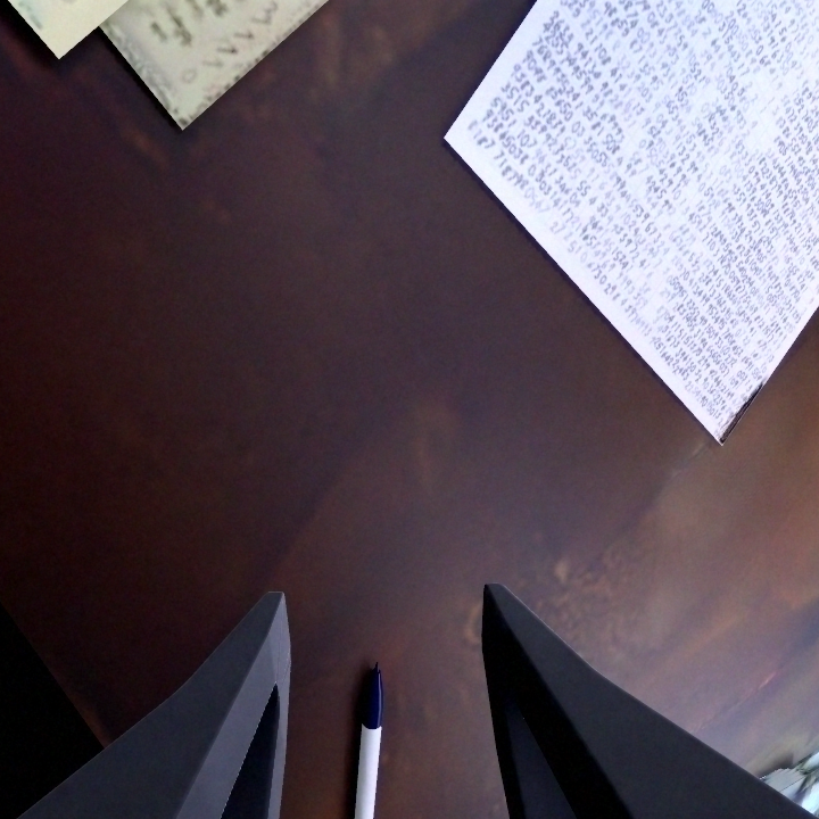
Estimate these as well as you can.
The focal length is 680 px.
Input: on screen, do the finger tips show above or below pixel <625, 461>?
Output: In the picture, the finger tips are below pixel <625, 461>.
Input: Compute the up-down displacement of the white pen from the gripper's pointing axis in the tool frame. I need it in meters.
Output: Should be 0.148 m down.
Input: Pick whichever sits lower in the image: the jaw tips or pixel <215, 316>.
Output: In the image, the jaw tips appear lower than pixel <215, 316>.
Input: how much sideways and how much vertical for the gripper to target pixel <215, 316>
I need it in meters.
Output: Correction is 0.044 m left and 0.025 m up.
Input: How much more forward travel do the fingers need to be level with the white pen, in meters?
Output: Approx. 0.089 m.
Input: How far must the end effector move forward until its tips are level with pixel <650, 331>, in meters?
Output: Something like 0.163 m.
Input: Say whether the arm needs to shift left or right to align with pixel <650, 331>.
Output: Looks like right.
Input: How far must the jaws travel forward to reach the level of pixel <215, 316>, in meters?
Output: About 0.088 m, forward only.
